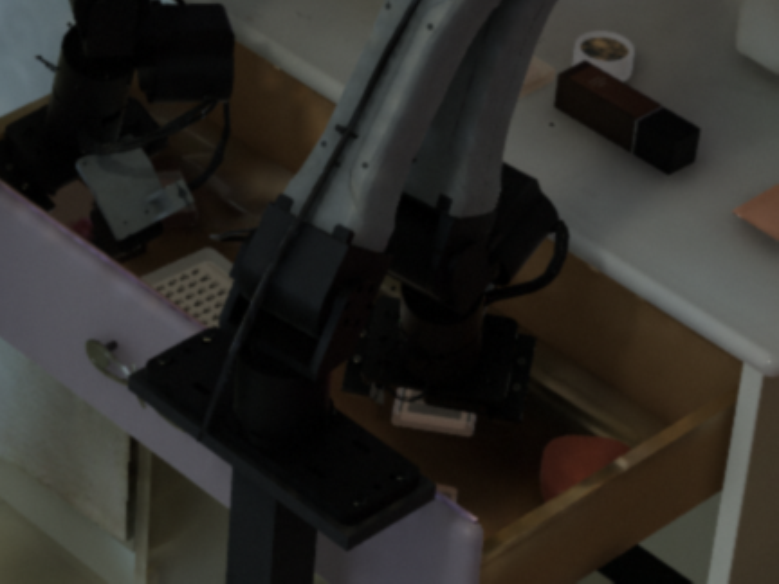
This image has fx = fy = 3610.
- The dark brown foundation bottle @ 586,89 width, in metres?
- 0.04m
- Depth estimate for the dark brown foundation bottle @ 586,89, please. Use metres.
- 2.67m
